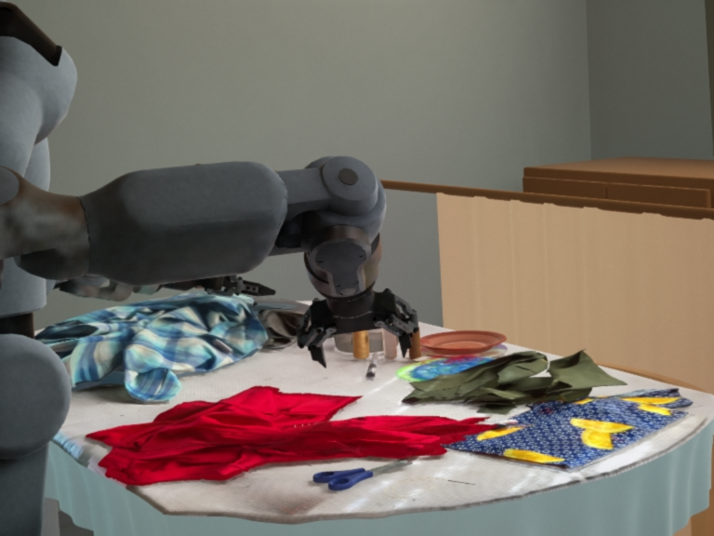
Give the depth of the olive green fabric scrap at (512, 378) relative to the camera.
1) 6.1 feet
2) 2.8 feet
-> 1)
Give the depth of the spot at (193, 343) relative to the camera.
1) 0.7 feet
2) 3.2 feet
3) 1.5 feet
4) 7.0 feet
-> 4)
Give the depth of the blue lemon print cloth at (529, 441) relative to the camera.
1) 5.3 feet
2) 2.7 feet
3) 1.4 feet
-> 1)
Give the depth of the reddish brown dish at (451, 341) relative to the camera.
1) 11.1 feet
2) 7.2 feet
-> 2)
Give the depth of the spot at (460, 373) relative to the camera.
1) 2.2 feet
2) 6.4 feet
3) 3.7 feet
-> 2)
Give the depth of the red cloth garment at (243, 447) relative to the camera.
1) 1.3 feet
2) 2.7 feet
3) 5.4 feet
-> 3)
